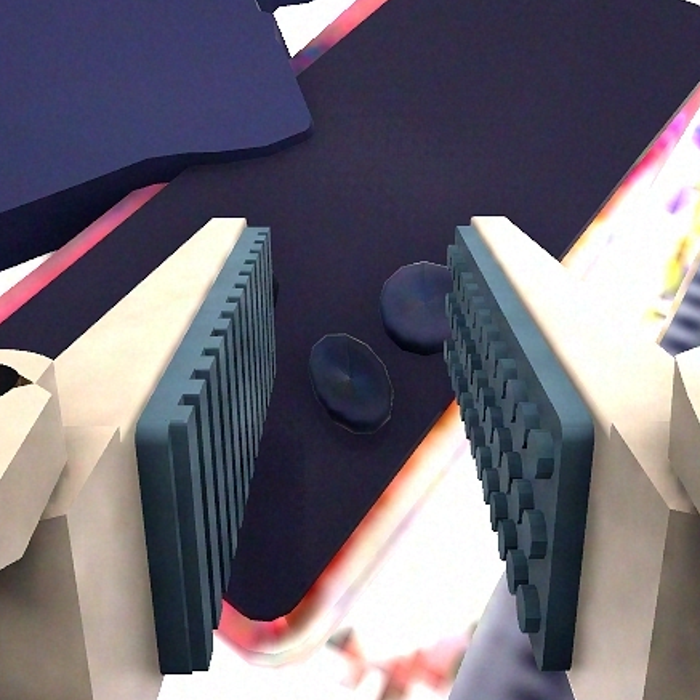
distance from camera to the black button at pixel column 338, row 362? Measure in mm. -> Somewhere near 120 mm.
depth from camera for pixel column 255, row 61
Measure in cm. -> 15.6 cm from the camera.
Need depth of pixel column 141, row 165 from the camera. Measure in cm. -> 14.3 cm from the camera.
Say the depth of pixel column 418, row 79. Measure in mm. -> The depth is 157 mm.
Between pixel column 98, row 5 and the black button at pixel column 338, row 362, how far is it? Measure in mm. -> Roughly 92 mm.
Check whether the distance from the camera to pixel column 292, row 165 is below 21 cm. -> Yes.
